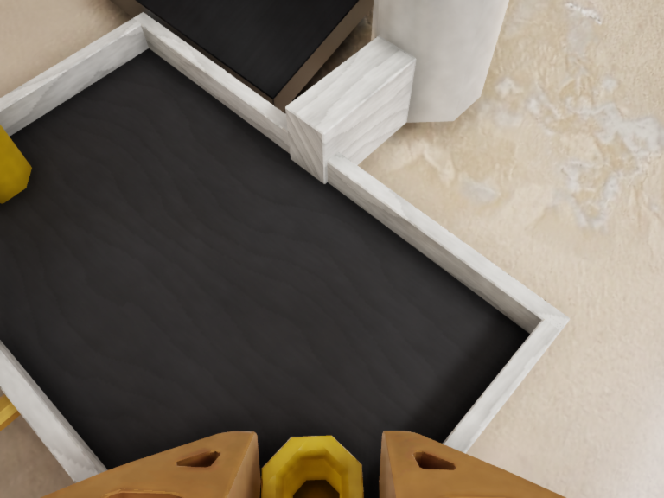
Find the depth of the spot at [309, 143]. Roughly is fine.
13 cm

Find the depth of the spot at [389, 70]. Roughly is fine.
13 cm

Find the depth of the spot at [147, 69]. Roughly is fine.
16 cm

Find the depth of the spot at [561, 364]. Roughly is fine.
15 cm

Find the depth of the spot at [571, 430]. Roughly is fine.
15 cm

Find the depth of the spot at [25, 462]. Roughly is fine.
14 cm

